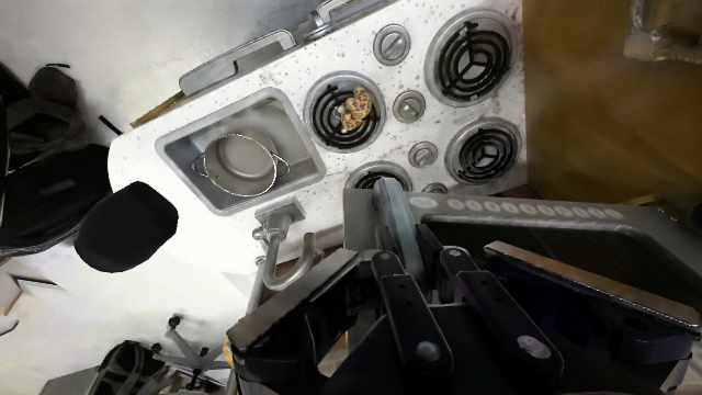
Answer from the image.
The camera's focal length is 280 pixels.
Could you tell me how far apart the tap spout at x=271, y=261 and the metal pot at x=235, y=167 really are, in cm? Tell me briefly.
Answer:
23.1 cm or so.
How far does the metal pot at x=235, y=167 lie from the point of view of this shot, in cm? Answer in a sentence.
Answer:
I'd estimate 58.2 cm.
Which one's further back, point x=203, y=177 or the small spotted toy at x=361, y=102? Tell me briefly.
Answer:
point x=203, y=177
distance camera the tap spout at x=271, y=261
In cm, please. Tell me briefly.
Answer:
Depth: 46.4 cm.
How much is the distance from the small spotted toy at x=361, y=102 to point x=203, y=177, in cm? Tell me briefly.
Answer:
35.4 cm
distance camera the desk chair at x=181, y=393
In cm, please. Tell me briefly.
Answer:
147.4 cm from the camera.
